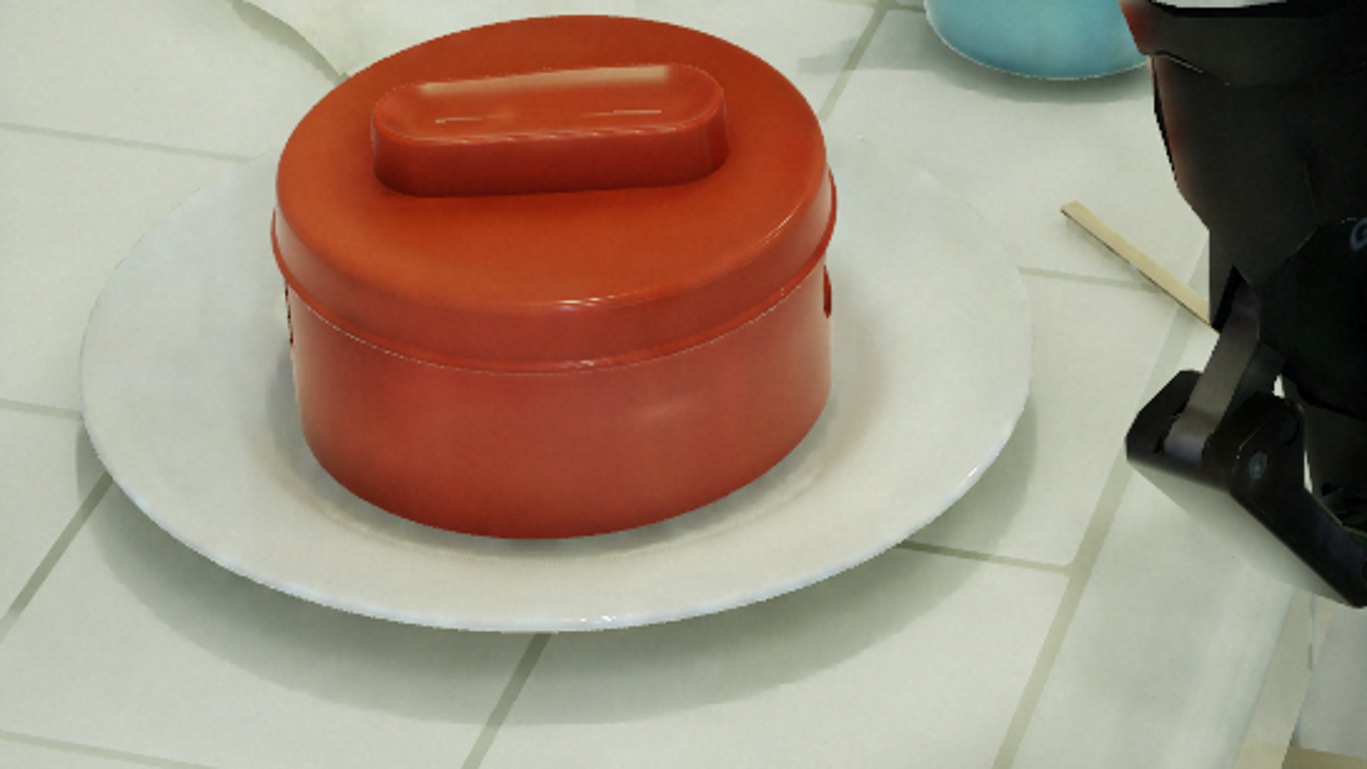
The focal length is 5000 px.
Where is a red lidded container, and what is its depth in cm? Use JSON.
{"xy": [504, 184], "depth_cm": 106.9}
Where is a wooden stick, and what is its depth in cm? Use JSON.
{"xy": [1140, 259], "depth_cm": 116.7}
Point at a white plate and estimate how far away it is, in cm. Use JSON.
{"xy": [266, 517], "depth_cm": 105.9}
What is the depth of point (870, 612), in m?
1.060
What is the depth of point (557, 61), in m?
1.113
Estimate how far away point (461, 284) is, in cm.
104.0
